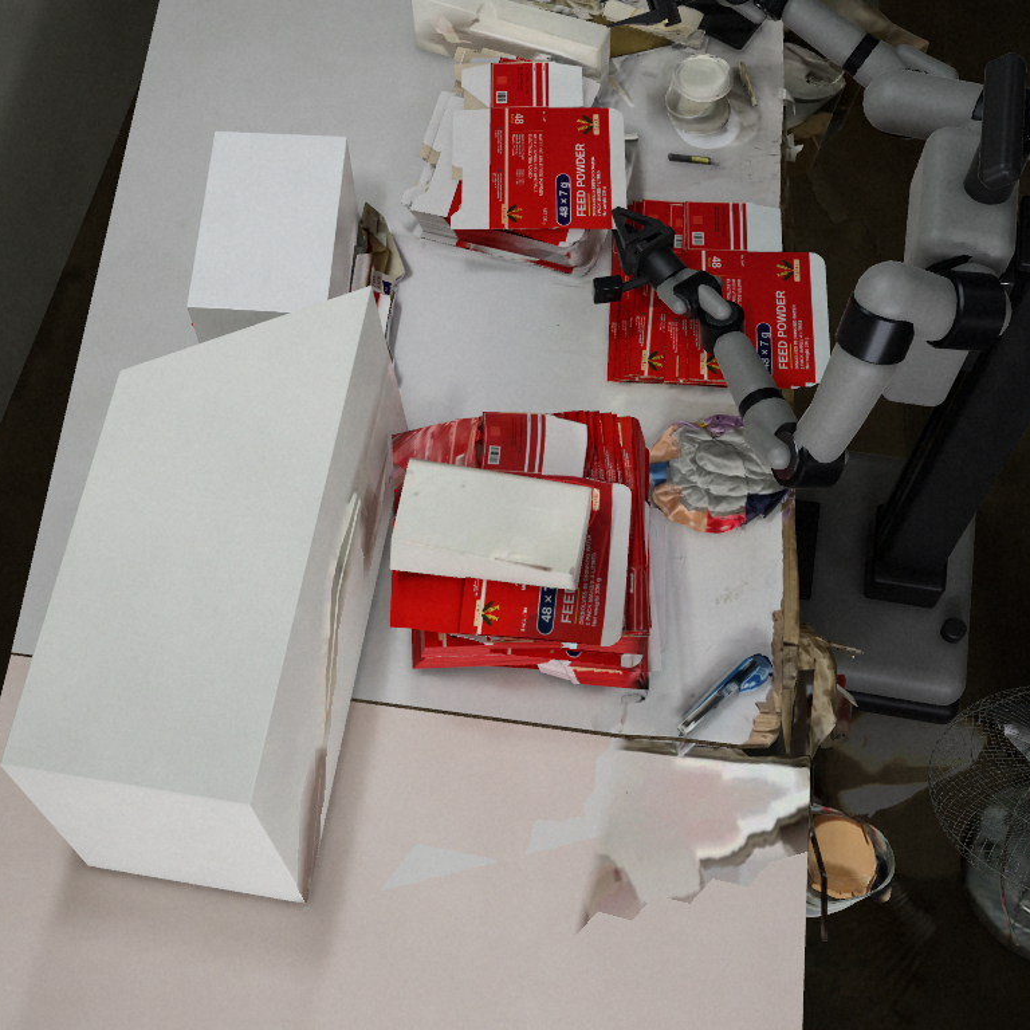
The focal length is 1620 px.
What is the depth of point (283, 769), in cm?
197.2
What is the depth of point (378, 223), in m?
2.559
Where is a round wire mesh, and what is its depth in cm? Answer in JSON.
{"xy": [989, 845], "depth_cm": 290.4}
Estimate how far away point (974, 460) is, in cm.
250.0
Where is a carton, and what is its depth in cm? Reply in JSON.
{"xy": [484, 610], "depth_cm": 213.2}
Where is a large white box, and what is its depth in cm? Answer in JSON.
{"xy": [170, 622], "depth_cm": 196.4}
